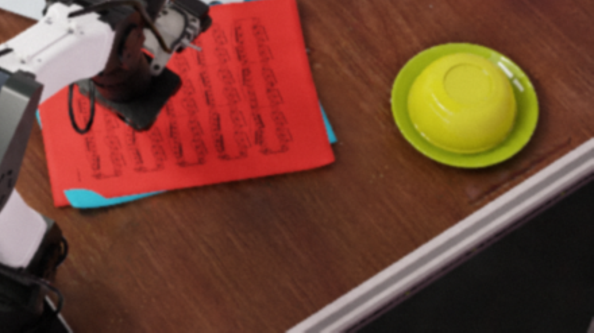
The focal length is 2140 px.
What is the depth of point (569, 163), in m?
2.254
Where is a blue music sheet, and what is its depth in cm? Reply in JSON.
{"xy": [77, 196], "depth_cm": 221.9}
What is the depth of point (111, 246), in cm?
219.7
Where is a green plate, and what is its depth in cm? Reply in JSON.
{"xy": [520, 89], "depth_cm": 229.2}
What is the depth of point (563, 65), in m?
2.324
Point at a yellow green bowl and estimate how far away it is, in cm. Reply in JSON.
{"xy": [443, 108], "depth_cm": 223.1}
